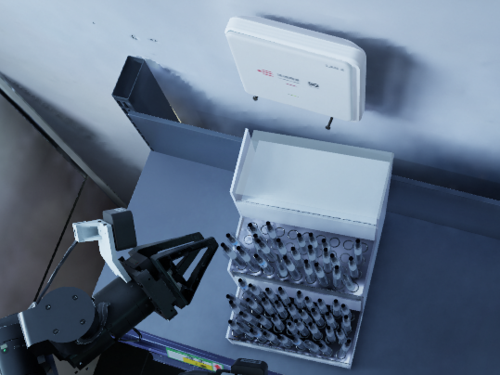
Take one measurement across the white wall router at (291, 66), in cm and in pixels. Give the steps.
Actual size ≈ 17.0 cm
Edges: (230, 50), (365, 85)
Size in pixels = sqrt((365 - 230)^2 + (85 - 50)^2) = 139 px
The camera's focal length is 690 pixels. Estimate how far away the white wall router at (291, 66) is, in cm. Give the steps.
Depth = focal length * actual size / size in pixels = 690 * 17.0 / 139 = 84.4 cm
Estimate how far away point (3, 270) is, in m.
1.560
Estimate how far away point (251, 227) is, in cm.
84.8
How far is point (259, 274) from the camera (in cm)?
92.2
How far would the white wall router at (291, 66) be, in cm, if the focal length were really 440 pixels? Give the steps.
Depth = focal length * actual size / size in pixels = 440 * 17.0 / 139 = 53.8 cm
